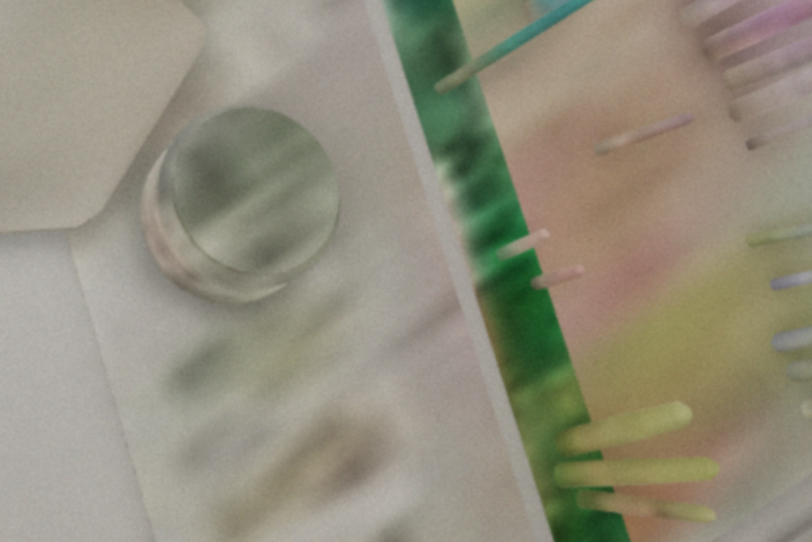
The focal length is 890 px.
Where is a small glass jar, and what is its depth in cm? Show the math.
Position in the image: (255, 173)
Endpoints: (167, 278), (311, 134)
Span in pixels = √((311 - 167)² + (278 - 134)²) = 204 px
Physical span ≈ 6.1 cm
Depth = focal length · physical span / span in pixels = 890 · 6.1 / 204 = 26.6 cm
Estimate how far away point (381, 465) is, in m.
0.291
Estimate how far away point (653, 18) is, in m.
0.378
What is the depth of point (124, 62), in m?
0.280
